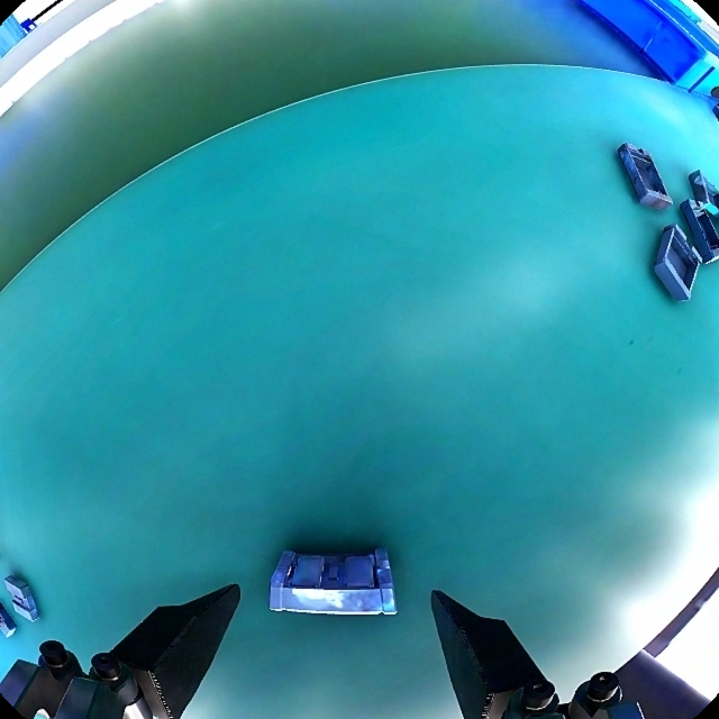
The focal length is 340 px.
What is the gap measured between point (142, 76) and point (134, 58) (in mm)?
58

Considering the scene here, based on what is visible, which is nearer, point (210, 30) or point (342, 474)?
point (342, 474)

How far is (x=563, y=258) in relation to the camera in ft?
0.472

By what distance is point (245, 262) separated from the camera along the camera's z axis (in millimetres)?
141

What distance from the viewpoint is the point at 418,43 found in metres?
0.180

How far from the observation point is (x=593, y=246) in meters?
0.146

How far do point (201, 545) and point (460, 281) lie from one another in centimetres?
16.5

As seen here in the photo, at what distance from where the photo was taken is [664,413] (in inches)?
5.28

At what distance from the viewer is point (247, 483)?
12.9 cm

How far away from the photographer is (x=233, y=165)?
148mm

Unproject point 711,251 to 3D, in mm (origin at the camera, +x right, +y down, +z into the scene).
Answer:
(251, -77, 137)

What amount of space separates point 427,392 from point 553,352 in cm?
6.4

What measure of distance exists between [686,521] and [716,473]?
4.4cm

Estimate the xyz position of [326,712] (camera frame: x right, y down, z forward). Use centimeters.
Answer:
(-1.8, 19.2, 11.1)

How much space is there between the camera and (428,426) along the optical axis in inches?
5.23

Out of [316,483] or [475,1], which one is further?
[475,1]

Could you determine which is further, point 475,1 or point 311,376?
point 475,1
